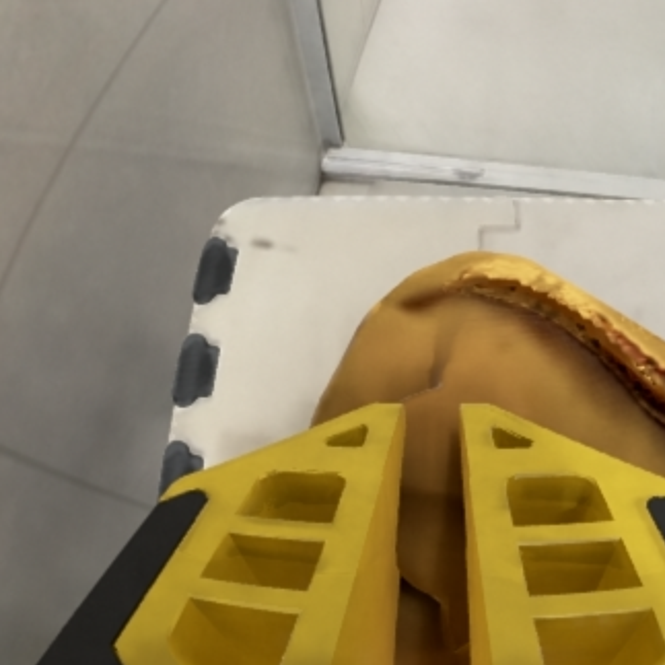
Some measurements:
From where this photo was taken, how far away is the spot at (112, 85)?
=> Somewhere near 25 cm.
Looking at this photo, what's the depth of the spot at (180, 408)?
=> Looks like 19 cm.
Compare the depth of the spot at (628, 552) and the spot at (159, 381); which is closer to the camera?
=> The spot at (628, 552) is in front.
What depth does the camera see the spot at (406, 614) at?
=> That's 9 cm.
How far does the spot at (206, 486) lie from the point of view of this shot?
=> The depth is 7 cm.
